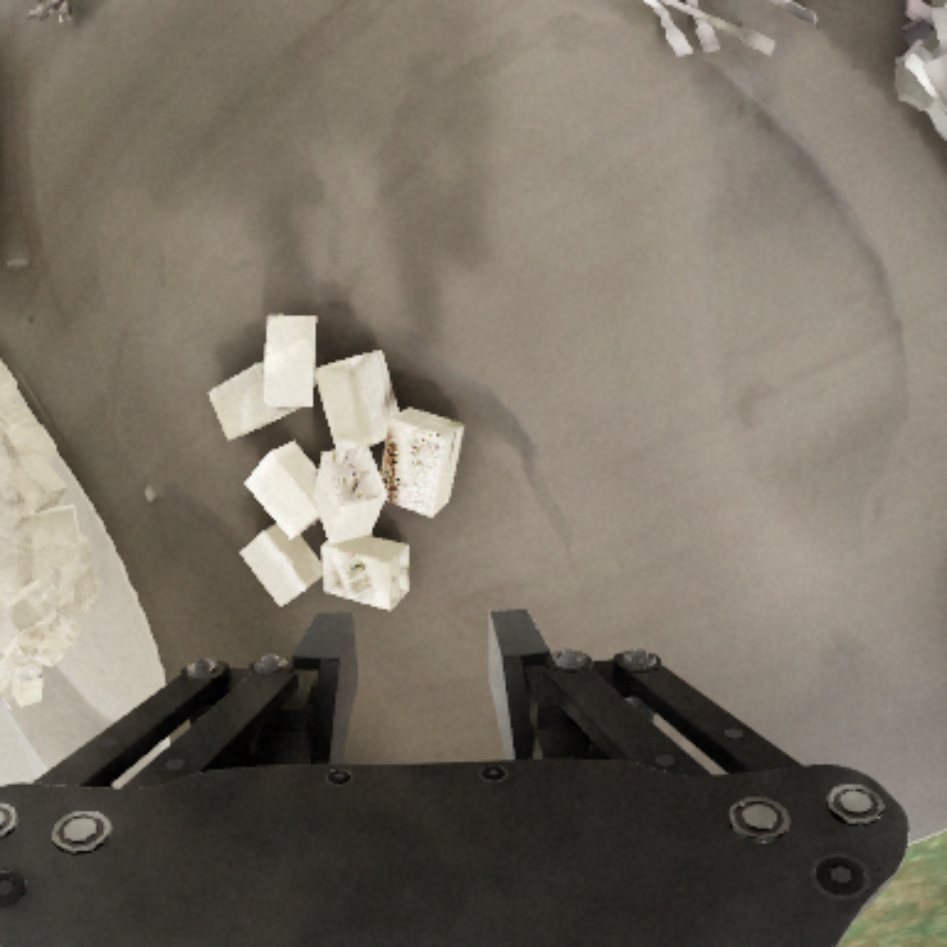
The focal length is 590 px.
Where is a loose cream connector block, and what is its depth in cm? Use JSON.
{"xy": [371, 575], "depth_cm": 17.6}
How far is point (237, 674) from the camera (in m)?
0.084
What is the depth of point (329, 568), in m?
0.183
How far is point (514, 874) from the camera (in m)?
0.038
